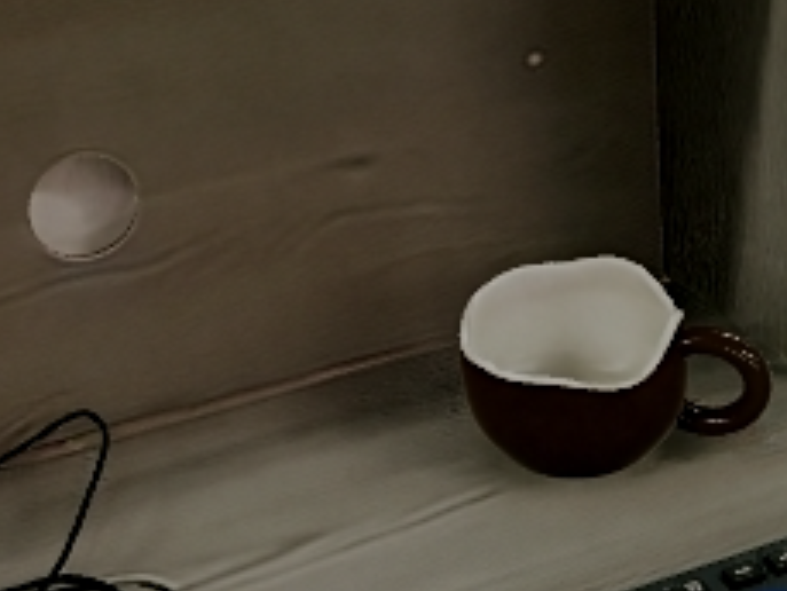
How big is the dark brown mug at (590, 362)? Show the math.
True span ≈ 10.7 cm
Opposite edges: (467, 403), (699, 326)
Span in pixels = √((699 − 467)² + (403 − 326)²) = 244 px
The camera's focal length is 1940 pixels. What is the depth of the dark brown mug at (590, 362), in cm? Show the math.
Depth = focal length × true span / span in pixels = 1940 × 10.7 / 244 = 85.1 cm
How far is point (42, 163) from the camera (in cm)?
87.2
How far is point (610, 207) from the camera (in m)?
1.012
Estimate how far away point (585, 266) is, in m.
0.902
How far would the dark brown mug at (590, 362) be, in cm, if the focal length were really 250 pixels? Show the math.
Depth = focal length × true span / span in pixels = 250 × 10.7 / 244 = 11.0 cm
